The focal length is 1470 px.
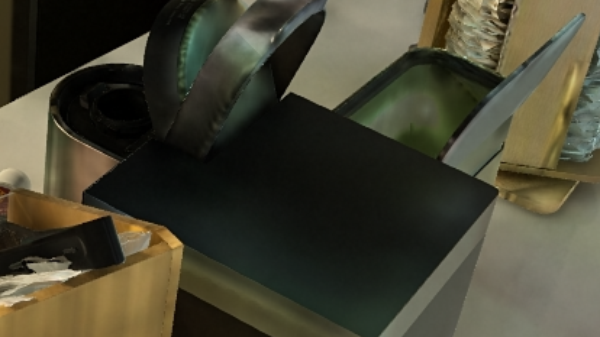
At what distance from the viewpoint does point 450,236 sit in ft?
3.308

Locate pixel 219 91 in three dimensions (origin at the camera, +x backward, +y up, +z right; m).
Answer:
(-0.994, 0.052, -0.054)

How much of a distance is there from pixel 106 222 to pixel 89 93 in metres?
0.353

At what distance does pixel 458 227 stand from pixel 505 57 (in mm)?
526

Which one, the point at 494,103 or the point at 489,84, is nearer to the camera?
the point at 494,103

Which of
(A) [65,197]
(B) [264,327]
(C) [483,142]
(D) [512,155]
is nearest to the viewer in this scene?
(B) [264,327]

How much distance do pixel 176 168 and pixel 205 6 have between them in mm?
117

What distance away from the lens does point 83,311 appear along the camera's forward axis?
817 mm

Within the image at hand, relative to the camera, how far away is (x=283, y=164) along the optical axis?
41.07 inches

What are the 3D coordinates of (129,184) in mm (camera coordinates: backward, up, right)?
(-998, -11, -116)

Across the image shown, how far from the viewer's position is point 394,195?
103.4 centimetres

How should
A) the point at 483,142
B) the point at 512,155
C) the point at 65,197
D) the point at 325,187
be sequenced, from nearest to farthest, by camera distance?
the point at 325,187
the point at 65,197
the point at 483,142
the point at 512,155

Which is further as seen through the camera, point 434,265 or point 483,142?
point 483,142

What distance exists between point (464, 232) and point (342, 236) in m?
0.088

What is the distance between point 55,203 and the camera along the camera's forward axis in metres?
0.938

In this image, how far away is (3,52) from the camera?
287.6cm

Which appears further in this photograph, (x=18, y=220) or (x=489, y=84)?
(x=489, y=84)

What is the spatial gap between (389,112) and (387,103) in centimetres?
1.2

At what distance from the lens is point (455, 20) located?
154.5 cm

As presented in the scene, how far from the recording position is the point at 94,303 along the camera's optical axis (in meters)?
0.819

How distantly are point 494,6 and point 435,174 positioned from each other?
0.467 m

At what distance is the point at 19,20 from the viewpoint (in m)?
2.838

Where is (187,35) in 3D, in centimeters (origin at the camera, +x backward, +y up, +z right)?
(-102.0, 9.3, -7.8)
